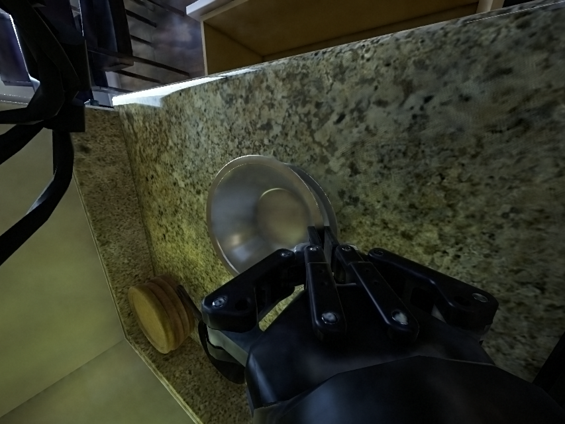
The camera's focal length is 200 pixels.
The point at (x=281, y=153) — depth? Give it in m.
0.253m.
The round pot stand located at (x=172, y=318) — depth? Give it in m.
0.485m.
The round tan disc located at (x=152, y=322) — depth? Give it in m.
0.521m.
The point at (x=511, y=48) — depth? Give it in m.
0.126m.
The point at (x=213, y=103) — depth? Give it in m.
0.299m.
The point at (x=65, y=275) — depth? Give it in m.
0.484m.
